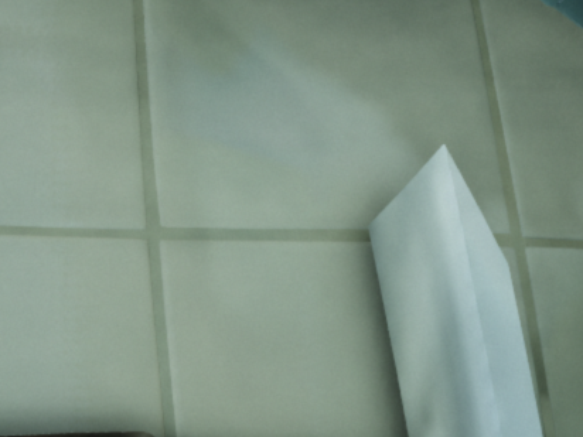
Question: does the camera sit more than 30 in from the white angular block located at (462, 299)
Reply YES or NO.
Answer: NO

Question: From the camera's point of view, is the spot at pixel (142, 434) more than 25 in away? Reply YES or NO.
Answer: NO

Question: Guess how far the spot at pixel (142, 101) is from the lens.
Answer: About 16.0 in

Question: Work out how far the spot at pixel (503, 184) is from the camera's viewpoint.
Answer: About 17.4 in

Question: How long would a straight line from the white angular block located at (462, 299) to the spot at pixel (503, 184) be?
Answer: About 3.5 in

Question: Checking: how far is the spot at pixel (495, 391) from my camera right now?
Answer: About 13.6 in

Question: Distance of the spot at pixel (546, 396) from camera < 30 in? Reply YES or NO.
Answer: YES

